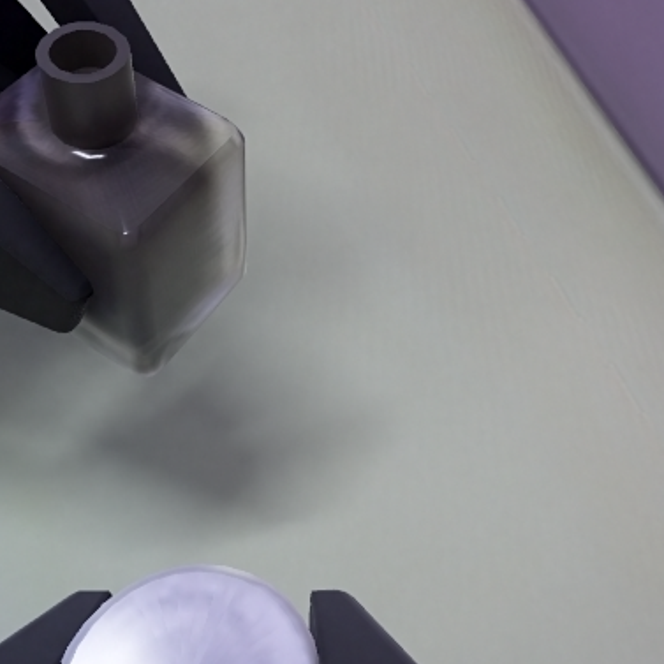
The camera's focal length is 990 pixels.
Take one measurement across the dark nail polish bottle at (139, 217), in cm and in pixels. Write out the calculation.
Physical size: about 4.3 cm
Edges: (3, 89), (225, 298)
Size in the image = sqrt((225 - 3)^2 + (298 - 89)^2) = 305 px
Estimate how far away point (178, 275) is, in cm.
13.3
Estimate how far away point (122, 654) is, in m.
0.058
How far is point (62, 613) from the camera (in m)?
0.068
